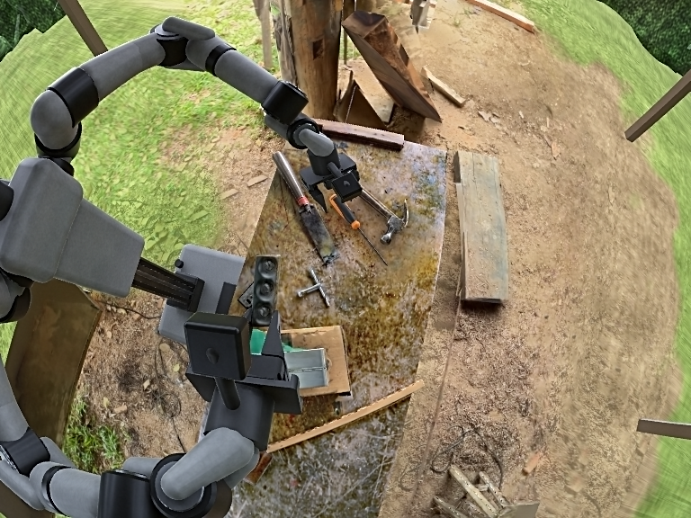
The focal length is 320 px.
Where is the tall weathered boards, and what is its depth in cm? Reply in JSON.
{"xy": [280, 39], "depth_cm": 88.6}
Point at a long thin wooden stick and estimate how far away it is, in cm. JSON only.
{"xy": [302, 435], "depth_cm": 66.9}
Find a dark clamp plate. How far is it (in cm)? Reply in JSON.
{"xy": [267, 294], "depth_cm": 33.1}
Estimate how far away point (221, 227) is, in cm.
163.5
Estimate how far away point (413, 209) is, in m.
0.84
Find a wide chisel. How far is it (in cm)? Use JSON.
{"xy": [317, 223], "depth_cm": 81.2}
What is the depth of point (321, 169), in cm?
57.3
